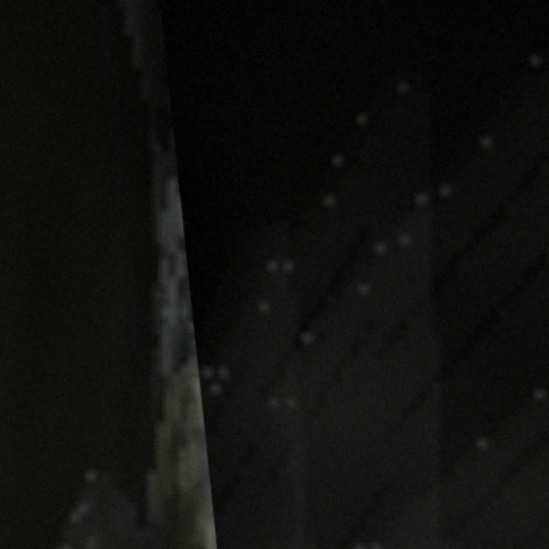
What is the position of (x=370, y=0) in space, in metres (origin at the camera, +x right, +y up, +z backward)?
(0.065, 0.185, -2.124)

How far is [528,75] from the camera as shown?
2149 millimetres

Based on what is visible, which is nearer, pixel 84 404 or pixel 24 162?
pixel 24 162

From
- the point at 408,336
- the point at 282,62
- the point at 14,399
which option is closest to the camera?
the point at 14,399

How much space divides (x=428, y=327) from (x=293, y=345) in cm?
10.4

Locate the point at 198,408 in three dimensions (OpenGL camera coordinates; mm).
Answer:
(-58, -102, -2382)

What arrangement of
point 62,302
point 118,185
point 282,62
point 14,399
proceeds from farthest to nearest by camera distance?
point 282,62 → point 118,185 → point 62,302 → point 14,399

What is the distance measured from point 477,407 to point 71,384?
0.533m

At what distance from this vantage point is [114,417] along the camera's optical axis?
6.719ft

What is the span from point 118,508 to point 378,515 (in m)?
0.421

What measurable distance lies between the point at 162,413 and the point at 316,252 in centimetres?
16.7

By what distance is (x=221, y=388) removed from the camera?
238.4cm

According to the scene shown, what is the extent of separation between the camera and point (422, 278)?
89.91 inches

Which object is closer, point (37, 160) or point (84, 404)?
point (37, 160)

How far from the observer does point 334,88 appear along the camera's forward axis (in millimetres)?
2178

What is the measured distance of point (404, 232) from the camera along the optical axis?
225.7cm

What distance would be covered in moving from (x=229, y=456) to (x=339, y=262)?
0.226 m

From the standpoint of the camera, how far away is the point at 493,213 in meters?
2.234

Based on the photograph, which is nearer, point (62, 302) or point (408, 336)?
point (62, 302)

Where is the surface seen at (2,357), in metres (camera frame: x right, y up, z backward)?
(-0.148, -0.045, -1.717)

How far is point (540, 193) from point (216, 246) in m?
0.244

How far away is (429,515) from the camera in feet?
8.024

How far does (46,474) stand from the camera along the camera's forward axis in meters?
1.844
